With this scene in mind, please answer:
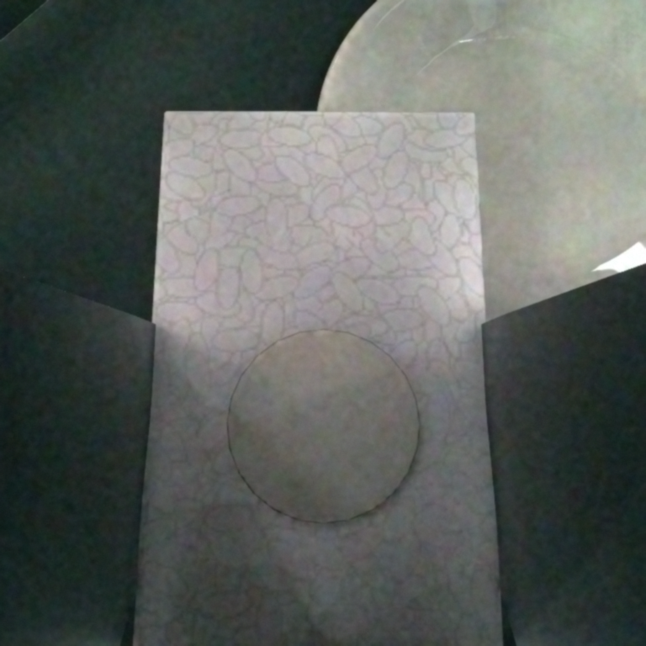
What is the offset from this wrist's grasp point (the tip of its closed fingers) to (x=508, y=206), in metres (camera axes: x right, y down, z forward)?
(0.044, -0.032, 0.074)

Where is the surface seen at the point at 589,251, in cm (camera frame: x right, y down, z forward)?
(6.0, -1.6, 15.6)

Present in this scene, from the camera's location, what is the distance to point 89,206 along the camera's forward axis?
0.16m

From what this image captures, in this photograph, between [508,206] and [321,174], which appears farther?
[508,206]

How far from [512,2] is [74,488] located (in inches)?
6.28

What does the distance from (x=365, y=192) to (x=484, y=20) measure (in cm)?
11.5

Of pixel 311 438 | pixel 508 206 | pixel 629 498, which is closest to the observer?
pixel 629 498

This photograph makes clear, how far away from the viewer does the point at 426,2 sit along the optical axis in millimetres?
164

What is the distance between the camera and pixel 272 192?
0.07 meters

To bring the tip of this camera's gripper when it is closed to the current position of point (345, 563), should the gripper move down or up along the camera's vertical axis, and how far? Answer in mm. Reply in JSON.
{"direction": "down", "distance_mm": 18}

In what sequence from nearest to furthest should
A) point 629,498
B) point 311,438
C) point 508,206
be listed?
point 629,498 → point 311,438 → point 508,206

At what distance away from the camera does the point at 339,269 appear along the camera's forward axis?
7.3 cm

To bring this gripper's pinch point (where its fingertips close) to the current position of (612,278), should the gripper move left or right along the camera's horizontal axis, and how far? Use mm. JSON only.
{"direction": "right", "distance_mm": 19}

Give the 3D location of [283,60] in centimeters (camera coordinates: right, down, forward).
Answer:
(-1.0, -6.4, 17.1)

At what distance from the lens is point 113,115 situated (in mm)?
168

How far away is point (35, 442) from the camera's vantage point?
0.146 ft

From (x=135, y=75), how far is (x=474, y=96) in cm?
8.2

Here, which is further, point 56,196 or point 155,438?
point 56,196

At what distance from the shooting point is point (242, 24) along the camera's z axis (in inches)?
6.83

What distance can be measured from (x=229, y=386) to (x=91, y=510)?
20 millimetres

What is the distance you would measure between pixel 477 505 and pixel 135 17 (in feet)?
0.51

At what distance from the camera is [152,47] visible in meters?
0.17

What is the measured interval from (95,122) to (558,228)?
0.366 feet

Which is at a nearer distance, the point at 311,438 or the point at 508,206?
the point at 311,438

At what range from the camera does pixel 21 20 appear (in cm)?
17.5

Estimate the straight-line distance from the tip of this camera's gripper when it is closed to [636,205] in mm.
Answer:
109

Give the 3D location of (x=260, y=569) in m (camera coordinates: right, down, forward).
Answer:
(-0.006, 0.023, 0.066)
